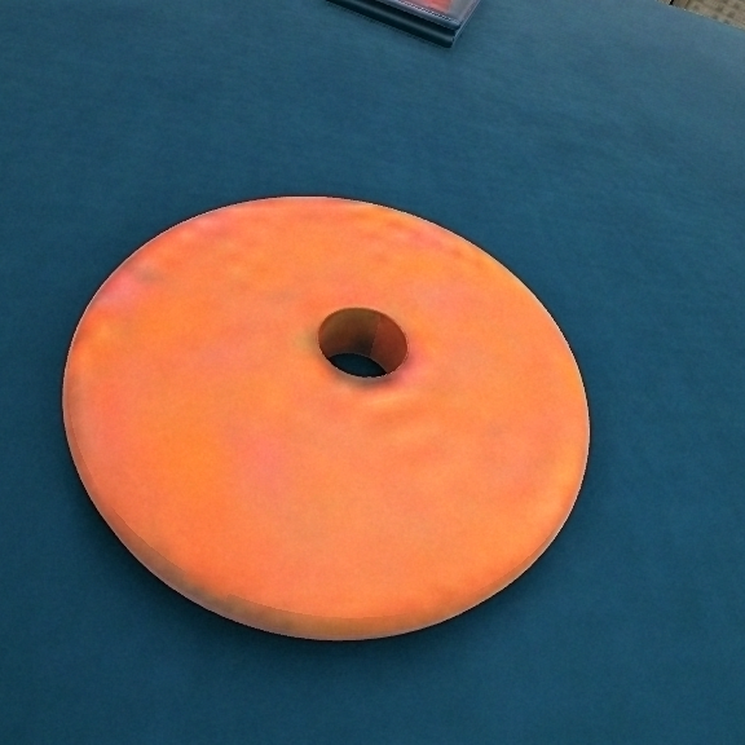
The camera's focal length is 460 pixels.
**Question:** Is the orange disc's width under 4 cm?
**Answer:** No.

